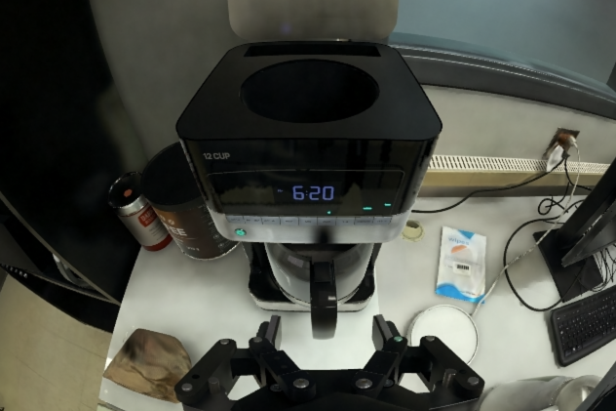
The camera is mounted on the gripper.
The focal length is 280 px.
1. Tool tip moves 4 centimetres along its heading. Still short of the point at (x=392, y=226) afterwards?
yes
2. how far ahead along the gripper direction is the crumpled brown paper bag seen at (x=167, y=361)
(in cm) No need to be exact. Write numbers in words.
twelve centimetres
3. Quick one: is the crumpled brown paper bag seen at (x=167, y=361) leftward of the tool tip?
yes
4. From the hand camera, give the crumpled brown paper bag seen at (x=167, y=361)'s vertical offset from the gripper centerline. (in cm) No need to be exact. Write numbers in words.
fifteen centimetres down
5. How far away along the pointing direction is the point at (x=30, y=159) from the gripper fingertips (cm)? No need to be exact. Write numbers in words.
four centimetres
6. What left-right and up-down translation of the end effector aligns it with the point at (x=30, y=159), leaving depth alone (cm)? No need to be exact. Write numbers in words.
forty centimetres left, fourteen centimetres up
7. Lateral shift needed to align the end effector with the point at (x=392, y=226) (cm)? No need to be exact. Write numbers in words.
six centimetres right
